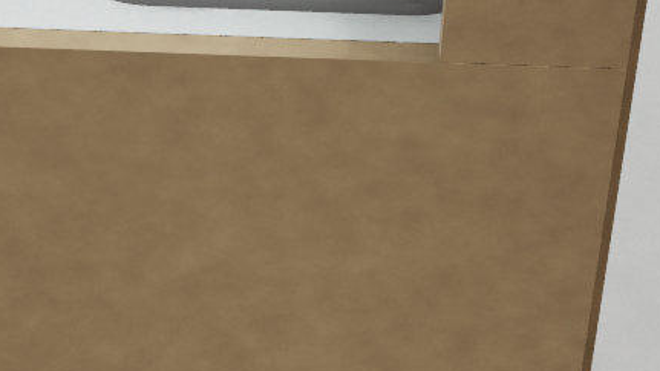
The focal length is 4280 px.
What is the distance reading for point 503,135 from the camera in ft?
5.590

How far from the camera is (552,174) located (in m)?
1.719

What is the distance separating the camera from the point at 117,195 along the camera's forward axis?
172.5 cm

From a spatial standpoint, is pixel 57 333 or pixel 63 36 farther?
pixel 57 333

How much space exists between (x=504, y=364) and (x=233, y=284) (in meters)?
0.123

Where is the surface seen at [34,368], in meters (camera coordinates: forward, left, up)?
(1.798, 0.124, -0.077)

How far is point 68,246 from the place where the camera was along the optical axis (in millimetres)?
1746

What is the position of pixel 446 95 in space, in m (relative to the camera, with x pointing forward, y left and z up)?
(1.688, -0.046, 0.035)

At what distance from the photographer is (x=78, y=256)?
5.743 ft

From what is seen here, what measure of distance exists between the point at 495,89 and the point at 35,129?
18.3 centimetres

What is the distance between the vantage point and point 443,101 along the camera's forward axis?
169.0cm

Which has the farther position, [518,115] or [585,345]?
[585,345]

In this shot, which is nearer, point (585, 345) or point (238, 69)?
point (238, 69)

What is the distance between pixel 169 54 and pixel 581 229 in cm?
19.2

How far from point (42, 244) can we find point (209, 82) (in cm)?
11.5

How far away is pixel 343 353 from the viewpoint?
1.793 m

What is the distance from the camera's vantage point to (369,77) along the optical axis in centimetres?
168.0

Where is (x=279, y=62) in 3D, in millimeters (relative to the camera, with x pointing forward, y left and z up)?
(1674, 20, 48)

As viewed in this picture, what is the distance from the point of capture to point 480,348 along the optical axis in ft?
5.878

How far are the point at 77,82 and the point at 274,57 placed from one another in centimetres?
7.9

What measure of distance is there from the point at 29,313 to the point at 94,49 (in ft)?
0.501
